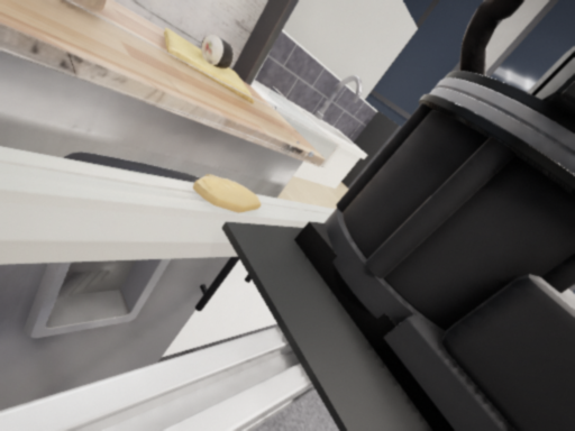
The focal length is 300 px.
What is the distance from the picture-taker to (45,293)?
0.288 m

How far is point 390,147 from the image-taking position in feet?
0.427

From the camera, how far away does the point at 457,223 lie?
0.320 ft

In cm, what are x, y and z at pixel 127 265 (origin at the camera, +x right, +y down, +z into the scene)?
(-20.4, 6.4, 37.9)

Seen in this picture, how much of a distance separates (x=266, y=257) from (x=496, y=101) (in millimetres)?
91

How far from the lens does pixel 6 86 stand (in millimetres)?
177

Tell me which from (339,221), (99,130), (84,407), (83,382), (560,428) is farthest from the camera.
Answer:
(83,382)

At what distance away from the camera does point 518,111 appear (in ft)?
0.279

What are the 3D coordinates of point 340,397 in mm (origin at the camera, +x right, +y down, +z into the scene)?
(15, 52, 84)

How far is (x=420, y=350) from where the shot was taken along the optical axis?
9.6 cm

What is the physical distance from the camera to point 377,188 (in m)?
0.124

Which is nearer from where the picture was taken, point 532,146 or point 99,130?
point 532,146

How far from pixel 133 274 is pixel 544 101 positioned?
16.51 inches

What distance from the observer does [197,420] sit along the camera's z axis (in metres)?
0.062

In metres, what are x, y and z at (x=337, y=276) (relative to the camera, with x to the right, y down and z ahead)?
(0.021, 0.025, 0.123)

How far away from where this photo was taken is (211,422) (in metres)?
0.064

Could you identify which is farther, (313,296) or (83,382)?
(83,382)

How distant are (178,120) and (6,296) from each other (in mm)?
235

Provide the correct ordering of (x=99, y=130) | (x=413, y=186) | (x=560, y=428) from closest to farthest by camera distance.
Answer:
(x=560, y=428)
(x=413, y=186)
(x=99, y=130)

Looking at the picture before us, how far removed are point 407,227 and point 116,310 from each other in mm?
400

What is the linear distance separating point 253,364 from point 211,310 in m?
0.577

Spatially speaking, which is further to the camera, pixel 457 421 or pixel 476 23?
pixel 476 23

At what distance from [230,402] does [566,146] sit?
0.354 ft
